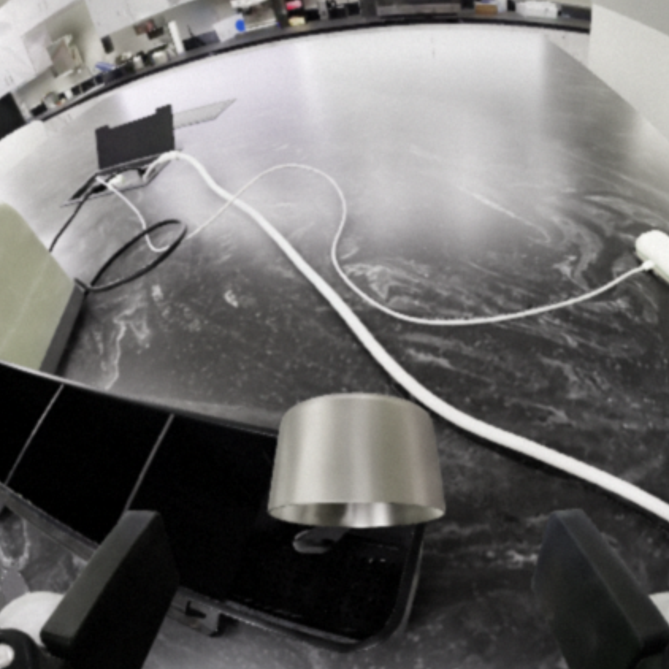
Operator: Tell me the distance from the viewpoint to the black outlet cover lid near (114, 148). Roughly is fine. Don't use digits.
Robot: twenty-seven inches
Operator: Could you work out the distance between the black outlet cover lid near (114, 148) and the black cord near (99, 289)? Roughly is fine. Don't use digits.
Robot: eighteen inches
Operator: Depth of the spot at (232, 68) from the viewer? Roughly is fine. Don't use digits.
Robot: forty-four inches
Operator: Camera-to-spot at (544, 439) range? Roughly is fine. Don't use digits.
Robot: nine inches
